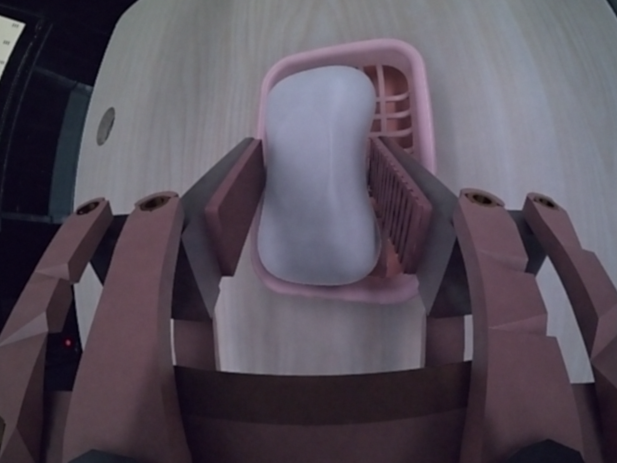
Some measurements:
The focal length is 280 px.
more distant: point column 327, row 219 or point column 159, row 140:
Point column 159, row 140.
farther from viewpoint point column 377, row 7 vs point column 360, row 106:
Point column 377, row 7.
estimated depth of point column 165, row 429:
0.6 inches.
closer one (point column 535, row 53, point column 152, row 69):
Point column 535, row 53.
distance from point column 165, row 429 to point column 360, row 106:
4.2 inches.
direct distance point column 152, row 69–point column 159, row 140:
3.9 inches.
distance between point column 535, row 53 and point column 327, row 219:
6.3 inches.
